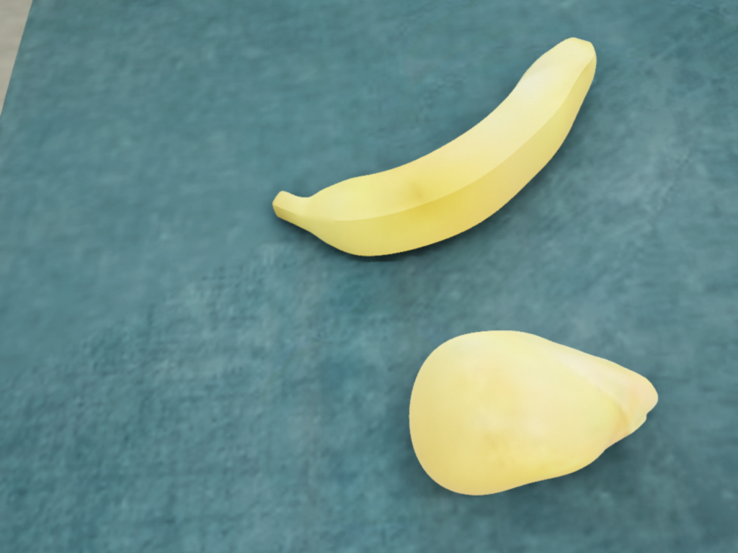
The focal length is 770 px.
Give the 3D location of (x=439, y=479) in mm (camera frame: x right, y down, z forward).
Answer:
(23, 67, 252)

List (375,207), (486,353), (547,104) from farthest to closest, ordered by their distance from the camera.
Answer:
(547,104) → (375,207) → (486,353)

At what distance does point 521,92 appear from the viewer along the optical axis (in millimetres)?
347

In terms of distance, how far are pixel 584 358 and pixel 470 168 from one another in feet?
0.332

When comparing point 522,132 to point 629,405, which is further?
point 522,132

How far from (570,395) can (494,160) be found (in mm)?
119

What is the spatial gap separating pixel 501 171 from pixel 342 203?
0.226 ft

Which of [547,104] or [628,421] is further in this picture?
[547,104]

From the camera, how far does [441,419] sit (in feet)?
0.797

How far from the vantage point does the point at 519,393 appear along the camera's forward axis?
0.240 m

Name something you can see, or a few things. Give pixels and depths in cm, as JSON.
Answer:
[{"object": "long yellow fruit", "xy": [465, 198], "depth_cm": 32.2}]

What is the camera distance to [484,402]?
0.775 feet

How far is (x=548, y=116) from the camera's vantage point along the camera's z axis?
340 mm

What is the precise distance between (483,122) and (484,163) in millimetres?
24

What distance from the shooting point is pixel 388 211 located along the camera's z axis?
0.317 meters

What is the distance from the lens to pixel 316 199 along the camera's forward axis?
1.103 feet

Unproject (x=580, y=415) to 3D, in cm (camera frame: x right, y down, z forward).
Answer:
(6.7, 4.4, 24.4)

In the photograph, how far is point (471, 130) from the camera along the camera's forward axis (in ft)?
1.098
